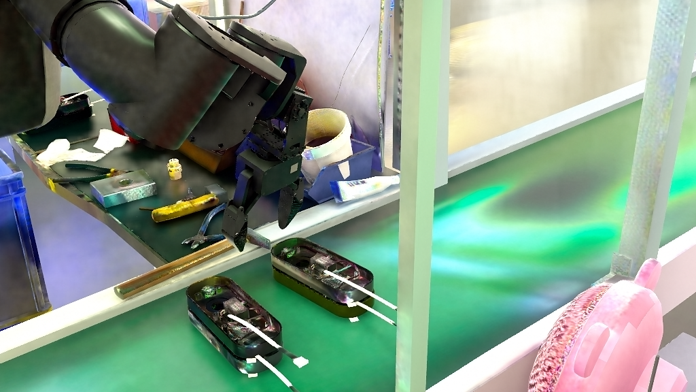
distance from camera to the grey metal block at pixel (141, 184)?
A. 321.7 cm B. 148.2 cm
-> B
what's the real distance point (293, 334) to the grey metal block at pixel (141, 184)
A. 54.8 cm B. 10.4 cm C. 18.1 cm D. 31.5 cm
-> A
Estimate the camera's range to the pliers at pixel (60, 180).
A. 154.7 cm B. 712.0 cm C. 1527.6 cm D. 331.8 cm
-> A
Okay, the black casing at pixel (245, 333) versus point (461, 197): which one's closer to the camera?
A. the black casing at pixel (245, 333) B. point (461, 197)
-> A
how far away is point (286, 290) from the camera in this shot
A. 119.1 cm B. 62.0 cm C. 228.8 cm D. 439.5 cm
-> A
